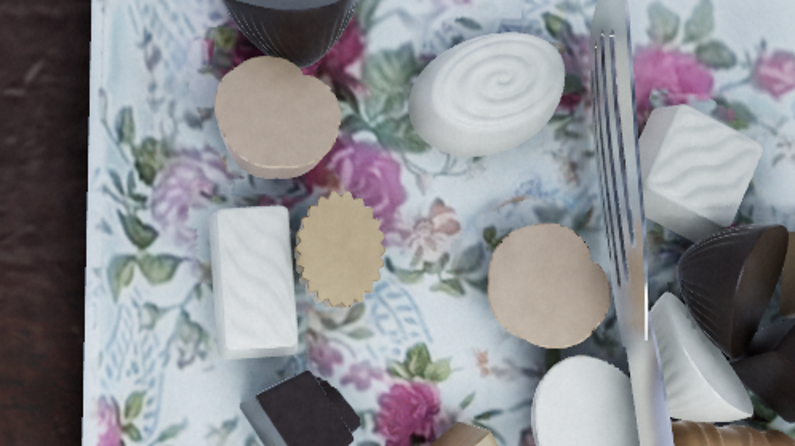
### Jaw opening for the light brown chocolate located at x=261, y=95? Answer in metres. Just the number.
0.030

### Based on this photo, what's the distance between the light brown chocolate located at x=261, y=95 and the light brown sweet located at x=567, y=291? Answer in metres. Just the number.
0.084

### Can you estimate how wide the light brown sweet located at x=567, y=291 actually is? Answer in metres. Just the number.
0.026

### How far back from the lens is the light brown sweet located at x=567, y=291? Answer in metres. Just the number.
0.262

